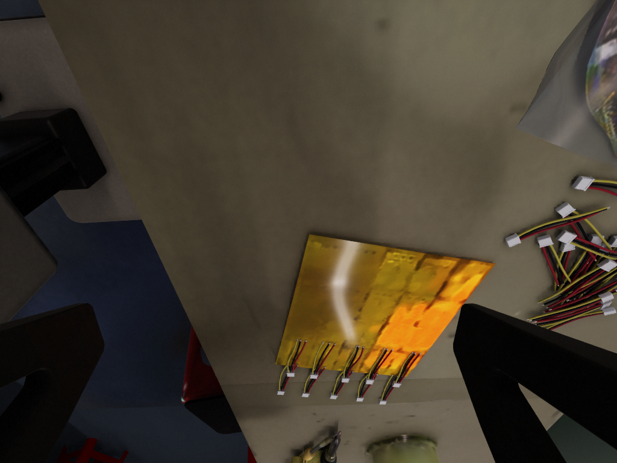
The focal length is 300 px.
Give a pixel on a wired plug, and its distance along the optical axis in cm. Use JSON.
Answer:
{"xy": [592, 302], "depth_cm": 20.0}

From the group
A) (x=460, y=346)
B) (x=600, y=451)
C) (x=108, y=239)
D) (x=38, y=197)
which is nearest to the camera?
(x=460, y=346)

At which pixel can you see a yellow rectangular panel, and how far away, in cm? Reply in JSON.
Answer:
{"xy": [346, 283], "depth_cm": 19.5}

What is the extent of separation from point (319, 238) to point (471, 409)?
0.283 m

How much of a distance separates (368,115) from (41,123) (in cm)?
73.5

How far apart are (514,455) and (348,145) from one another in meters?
0.122

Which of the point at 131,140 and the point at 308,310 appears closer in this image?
the point at 131,140

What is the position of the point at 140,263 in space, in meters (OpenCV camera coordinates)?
(-0.671, 0.127, 1.203)

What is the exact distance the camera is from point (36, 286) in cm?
42.3

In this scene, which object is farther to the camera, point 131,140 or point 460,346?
point 131,140

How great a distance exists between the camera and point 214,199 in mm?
162

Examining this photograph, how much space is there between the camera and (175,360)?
163.2 cm

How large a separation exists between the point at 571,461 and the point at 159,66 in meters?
0.670

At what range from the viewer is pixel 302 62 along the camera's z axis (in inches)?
4.83

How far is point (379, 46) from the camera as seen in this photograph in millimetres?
119

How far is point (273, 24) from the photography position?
4.53 inches

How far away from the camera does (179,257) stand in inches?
7.33

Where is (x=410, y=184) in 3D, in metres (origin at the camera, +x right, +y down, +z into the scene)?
(0.053, -0.025, 0.156)

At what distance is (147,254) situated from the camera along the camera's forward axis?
1174mm
